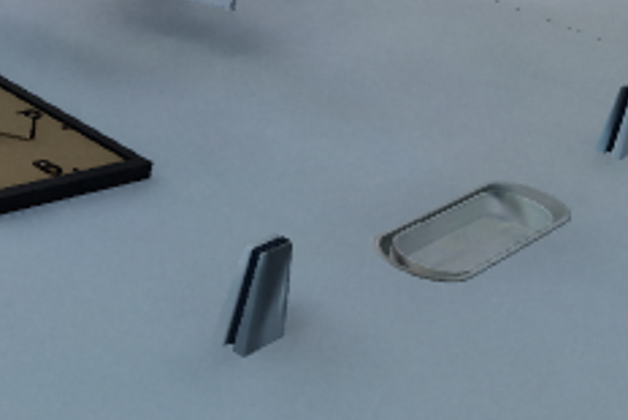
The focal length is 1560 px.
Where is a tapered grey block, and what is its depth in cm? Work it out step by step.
Pixel: (269, 258)
Opposite edges: (239, 354), (284, 238)
Apparent span = sqrt((284 - 239)^2 + (354 - 238)^2) = 124 px
True span: about 6.9 cm
Depth = focal length * true span / apparent span = 1560 * 6.9 / 124 = 86.8 cm
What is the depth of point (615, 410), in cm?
90.2
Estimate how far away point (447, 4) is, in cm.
169.1
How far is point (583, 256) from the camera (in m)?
1.107
